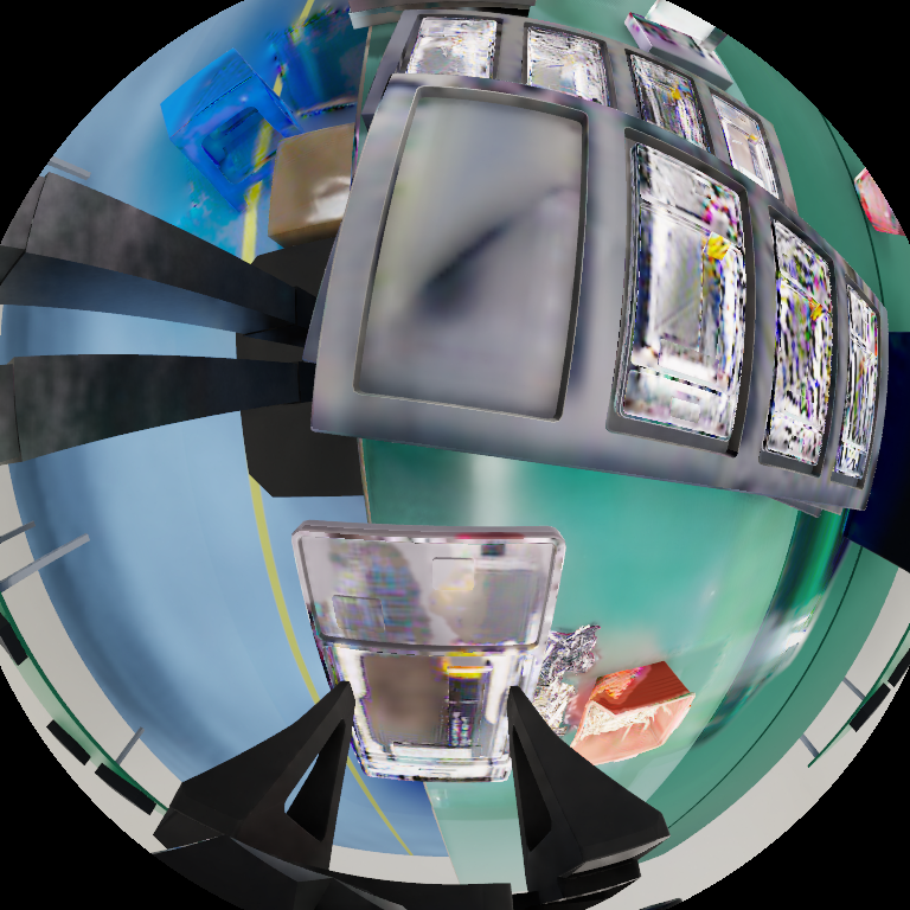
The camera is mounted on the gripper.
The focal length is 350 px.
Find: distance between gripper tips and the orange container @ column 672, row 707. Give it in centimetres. 37 centimeters
